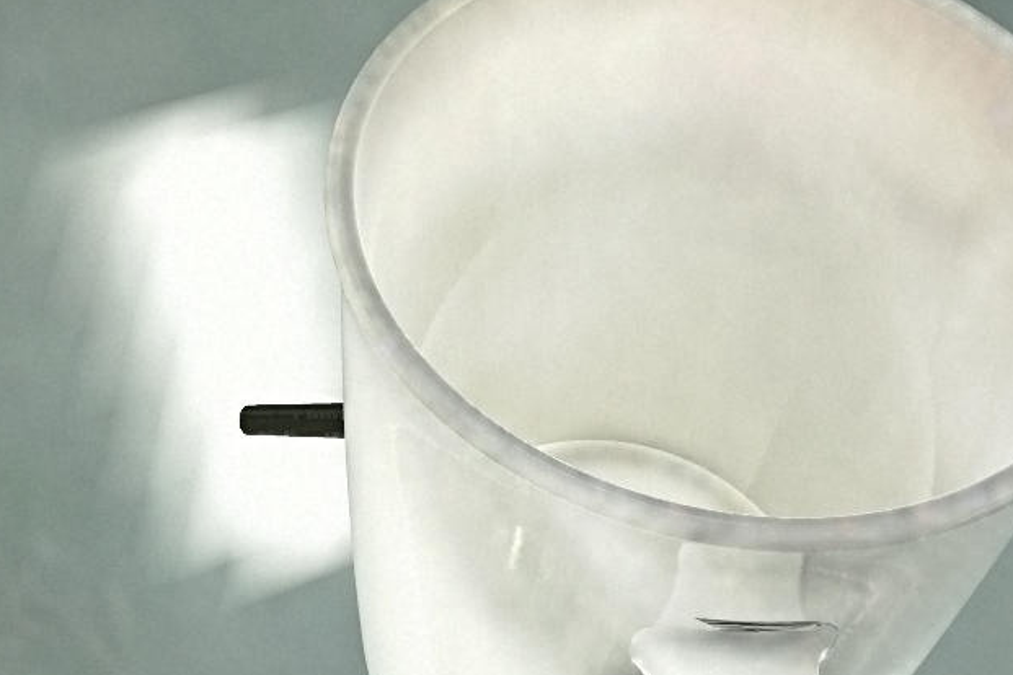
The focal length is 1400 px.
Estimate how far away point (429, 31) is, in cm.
16.8
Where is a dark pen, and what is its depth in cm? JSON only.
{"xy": [312, 424], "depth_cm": 35.1}
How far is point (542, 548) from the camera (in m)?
0.140
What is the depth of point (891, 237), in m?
0.196
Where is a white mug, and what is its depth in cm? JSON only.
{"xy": [834, 403], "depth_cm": 22.3}
